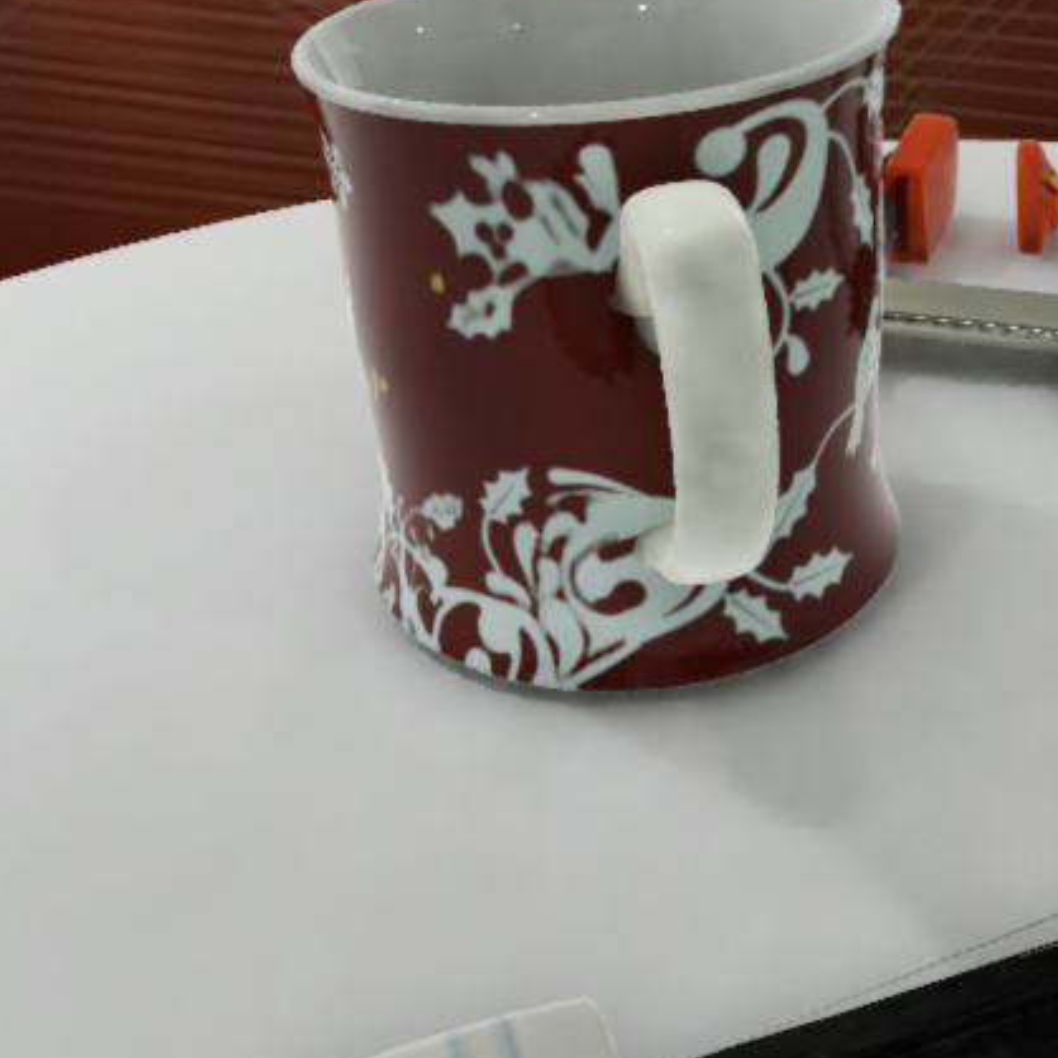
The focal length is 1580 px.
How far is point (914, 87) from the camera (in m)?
0.909
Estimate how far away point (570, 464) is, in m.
0.226
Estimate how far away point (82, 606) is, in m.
0.277
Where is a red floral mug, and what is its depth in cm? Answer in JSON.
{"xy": [707, 461], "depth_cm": 17.7}
